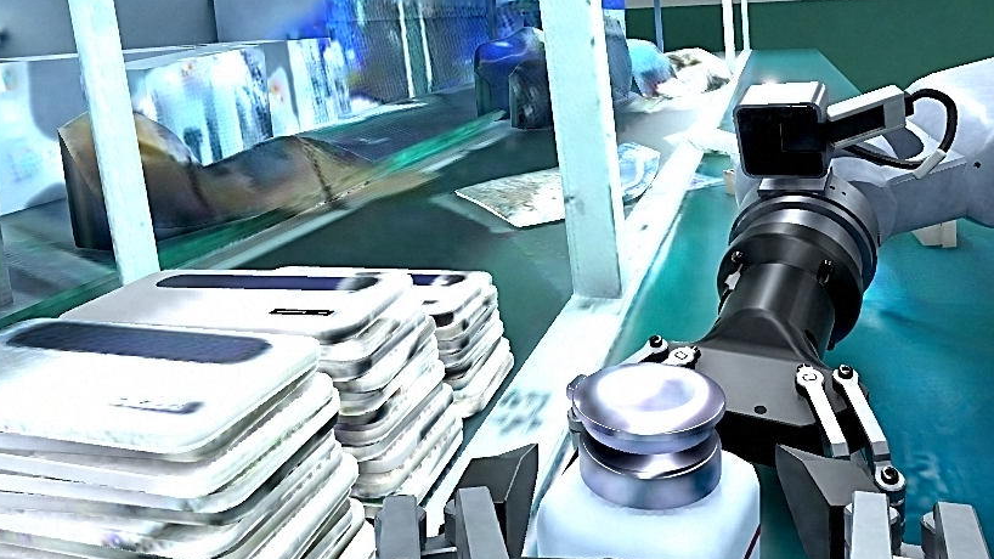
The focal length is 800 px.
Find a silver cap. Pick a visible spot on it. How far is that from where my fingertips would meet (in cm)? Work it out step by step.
Where the fingertips would meet: at (655, 452), depth ≈ 22.2 cm
Silver cap: at (628, 442), depth ≈ 20.8 cm
Ahead = object depth - fingertip depth = 20.8 - 22.2 = -1.4 cm
Right of the fingertips ≈ -0.9 cm
Down from the fingertips ≈ -0.8 cm
Straight-line distance = √(ahead² + right² + down²) = √((-1.4)² + (-0.9)² + (-0.8)²) = 1.8 cm
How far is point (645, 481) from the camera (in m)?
0.208
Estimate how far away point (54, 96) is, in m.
1.250
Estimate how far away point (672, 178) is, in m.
1.059
